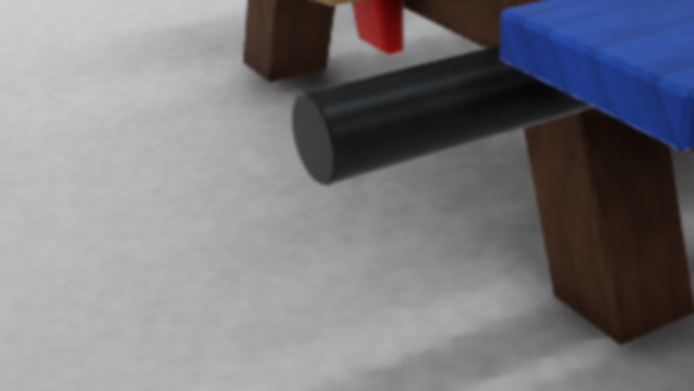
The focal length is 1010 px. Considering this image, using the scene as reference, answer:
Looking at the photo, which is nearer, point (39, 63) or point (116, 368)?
point (116, 368)

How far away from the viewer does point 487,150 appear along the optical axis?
209mm

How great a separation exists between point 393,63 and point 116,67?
0.07 meters

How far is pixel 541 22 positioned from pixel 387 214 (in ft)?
0.29

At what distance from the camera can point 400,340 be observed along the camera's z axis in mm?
153

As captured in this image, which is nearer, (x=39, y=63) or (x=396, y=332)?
(x=396, y=332)

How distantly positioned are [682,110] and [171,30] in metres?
0.21

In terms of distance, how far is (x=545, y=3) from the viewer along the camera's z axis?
0.11 metres

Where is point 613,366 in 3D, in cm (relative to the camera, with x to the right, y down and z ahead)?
(3.9, 2.5, 14.5)

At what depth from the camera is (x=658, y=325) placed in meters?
0.15

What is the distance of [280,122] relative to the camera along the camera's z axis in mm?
226

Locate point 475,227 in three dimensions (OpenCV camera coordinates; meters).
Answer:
(0.023, 0.006, 0.182)

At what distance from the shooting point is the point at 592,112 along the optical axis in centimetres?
14.3

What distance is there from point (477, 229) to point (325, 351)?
4.3 cm

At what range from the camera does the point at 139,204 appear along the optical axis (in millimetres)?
196

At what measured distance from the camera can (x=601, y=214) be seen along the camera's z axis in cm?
14.5
